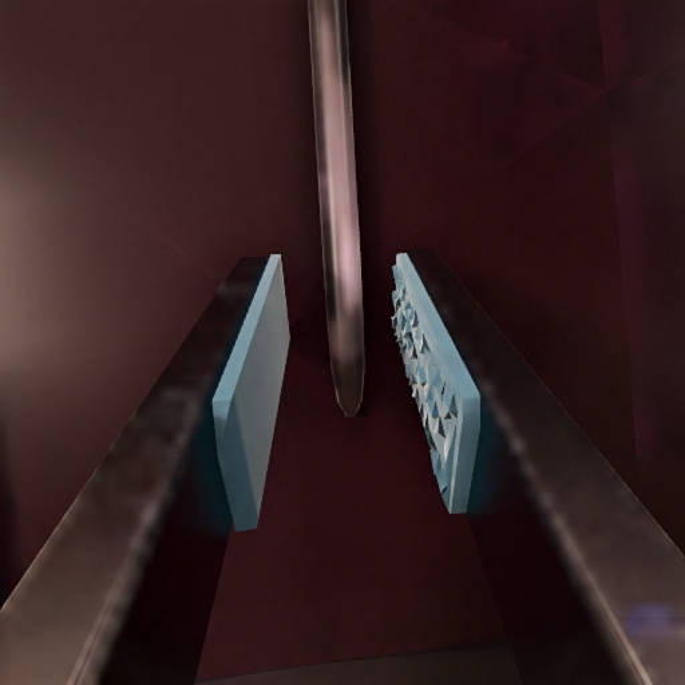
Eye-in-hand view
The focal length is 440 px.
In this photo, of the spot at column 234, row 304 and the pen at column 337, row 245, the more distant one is the pen at column 337, row 245.
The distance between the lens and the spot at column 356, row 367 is 102 millimeters.
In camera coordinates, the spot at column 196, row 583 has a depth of 41 millimeters.
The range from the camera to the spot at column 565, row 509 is 32 millimeters.
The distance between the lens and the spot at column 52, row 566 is 30 millimeters.
